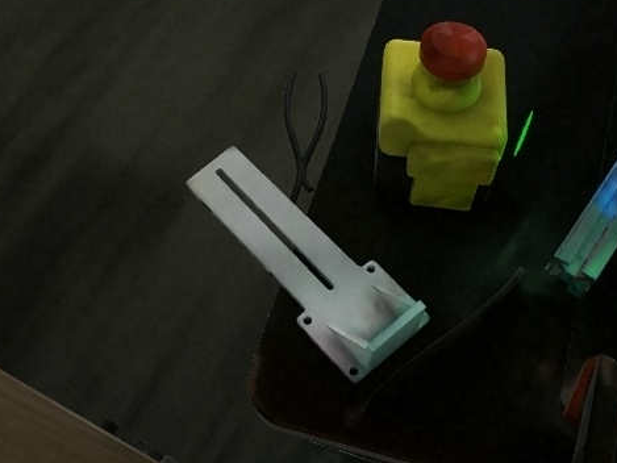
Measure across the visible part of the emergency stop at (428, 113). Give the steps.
Real span ≈ 7.0 cm
Edge pixels: (377, 110), (506, 119)
Span in pixels = √((506 - 377)² + (119 - 110)²) = 129 px
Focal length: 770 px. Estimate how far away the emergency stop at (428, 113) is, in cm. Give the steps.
Depth = focal length · real span / span in pixels = 770 · 7.0 / 129 = 41.8 cm
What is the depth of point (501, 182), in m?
0.482
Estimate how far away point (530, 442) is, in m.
0.411
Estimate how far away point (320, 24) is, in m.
1.612
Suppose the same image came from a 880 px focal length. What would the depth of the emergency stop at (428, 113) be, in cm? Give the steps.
Depth = focal length · real span / span in pixels = 880 · 7.0 / 129 = 47.8 cm
